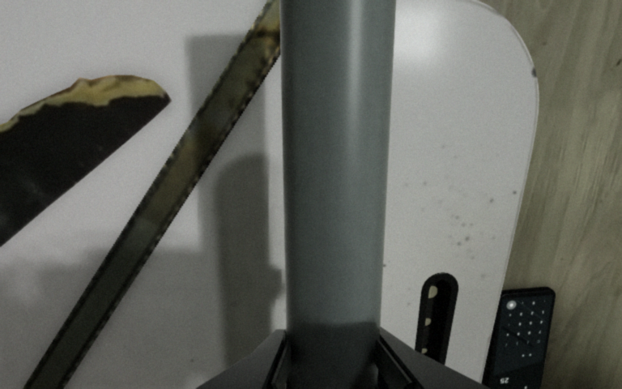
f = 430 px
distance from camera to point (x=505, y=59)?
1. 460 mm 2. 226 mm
2

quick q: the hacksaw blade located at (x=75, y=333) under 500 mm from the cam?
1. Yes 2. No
1

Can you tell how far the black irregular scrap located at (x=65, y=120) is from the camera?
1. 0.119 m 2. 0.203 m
2

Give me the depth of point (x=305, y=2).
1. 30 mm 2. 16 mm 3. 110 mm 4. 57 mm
3

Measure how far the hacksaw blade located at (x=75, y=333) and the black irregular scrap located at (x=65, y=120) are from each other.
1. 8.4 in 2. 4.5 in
2

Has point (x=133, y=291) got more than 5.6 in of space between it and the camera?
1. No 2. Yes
2

